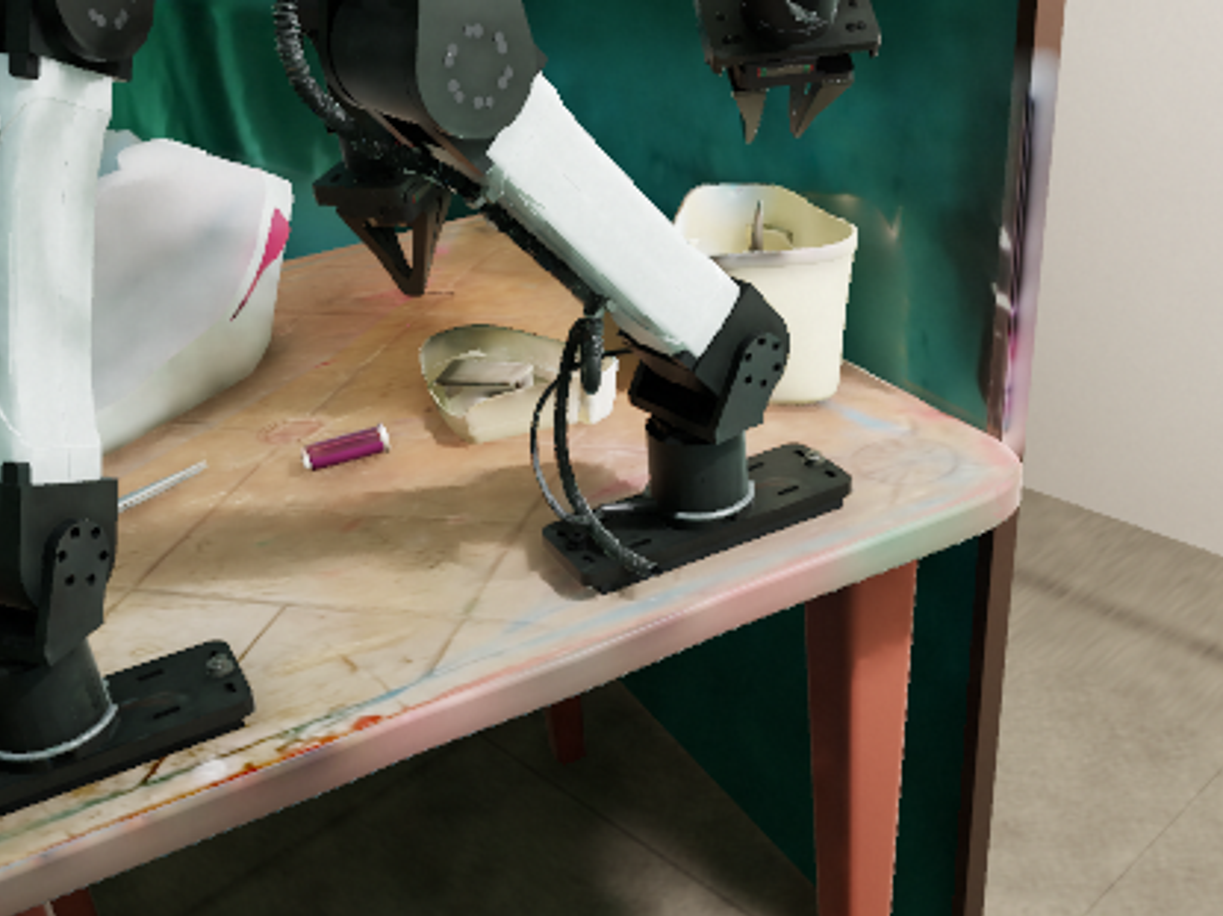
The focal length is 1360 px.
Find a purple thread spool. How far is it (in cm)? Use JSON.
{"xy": [378, 440], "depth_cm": 99.2}
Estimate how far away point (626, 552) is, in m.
0.820
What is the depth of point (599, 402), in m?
1.017
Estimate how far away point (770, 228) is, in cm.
111.4
